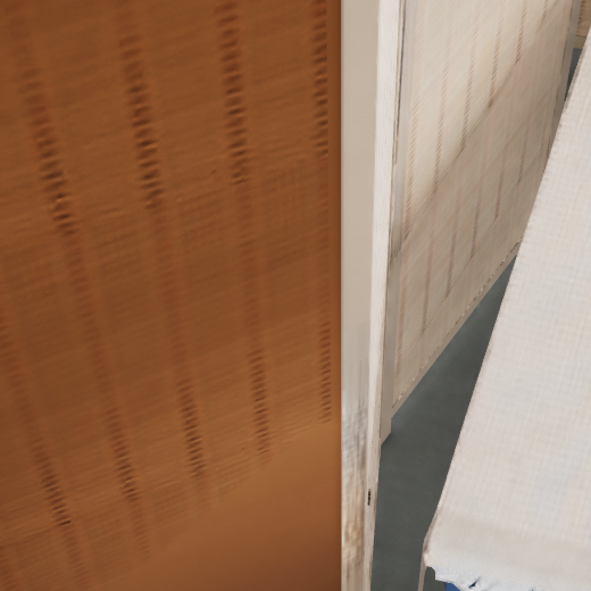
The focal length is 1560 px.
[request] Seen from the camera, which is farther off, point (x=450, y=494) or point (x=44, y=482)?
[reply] I think point (x=450, y=494).
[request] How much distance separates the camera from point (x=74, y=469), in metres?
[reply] Its depth is about 1.31 m.
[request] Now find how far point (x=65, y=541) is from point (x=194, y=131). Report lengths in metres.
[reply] Close to 0.51 m.
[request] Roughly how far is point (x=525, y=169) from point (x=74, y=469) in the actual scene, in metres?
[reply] Straight line: 1.39 m.
